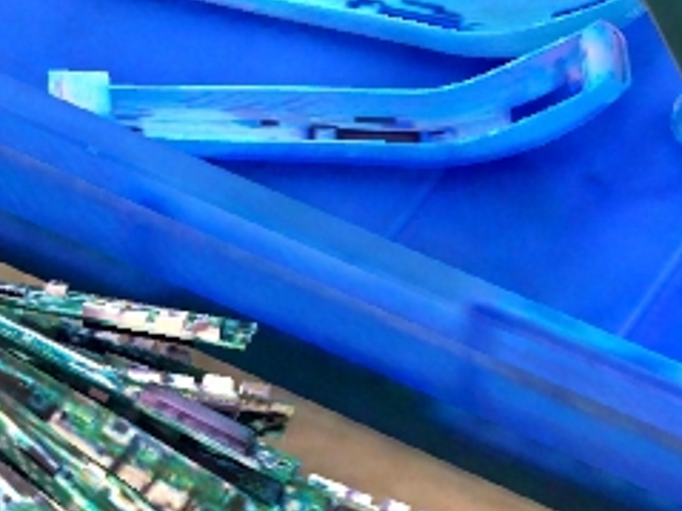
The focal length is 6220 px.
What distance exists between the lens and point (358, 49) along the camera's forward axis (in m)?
1.77

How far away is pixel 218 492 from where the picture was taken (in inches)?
61.63

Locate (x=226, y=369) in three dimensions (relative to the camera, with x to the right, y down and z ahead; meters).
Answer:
(-0.031, 0.031, 1.666)

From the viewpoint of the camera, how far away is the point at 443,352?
165.7 centimetres

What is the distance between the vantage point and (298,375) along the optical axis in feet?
5.49

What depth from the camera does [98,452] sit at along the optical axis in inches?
61.67

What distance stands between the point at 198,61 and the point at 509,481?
0.586 ft

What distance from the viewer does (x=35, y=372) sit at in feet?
5.14

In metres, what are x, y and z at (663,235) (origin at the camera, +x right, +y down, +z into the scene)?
(0.089, -0.006, 1.725)

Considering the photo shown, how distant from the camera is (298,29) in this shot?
5.817 feet

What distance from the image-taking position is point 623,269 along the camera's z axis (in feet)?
5.62
